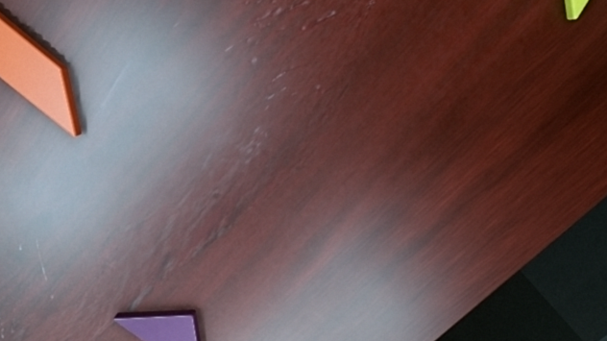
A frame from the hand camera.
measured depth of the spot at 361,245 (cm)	34.7
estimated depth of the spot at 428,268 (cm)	35.0
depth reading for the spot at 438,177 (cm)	33.1
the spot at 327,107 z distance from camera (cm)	32.1
